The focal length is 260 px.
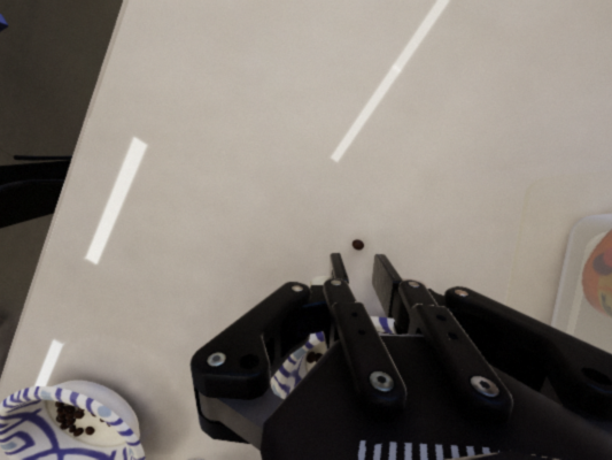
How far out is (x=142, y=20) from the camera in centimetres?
15.8

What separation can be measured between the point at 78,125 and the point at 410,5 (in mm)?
1319

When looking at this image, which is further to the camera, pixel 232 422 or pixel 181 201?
pixel 181 201

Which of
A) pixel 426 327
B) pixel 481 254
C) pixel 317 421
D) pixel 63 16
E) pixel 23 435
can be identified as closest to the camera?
pixel 317 421

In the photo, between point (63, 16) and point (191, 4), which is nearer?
point (191, 4)

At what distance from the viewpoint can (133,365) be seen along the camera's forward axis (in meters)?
0.25

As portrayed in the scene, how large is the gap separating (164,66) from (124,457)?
38.6 centimetres

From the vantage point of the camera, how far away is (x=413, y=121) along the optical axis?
173 mm

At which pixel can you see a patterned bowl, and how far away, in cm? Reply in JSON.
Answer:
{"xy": [26, 429], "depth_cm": 25.4}

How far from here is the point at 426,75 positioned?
16.4 cm

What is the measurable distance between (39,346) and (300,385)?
1.067ft

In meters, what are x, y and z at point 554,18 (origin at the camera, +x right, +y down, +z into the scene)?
(0.140, -0.119, 0.154)

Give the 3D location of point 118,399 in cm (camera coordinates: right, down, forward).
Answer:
(-18.9, 17.1, 25.3)

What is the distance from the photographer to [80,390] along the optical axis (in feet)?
0.79

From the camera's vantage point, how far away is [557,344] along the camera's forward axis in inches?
3.43

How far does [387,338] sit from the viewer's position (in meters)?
0.09

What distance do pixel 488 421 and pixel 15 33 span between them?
158.3cm

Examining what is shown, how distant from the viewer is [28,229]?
45.23 inches
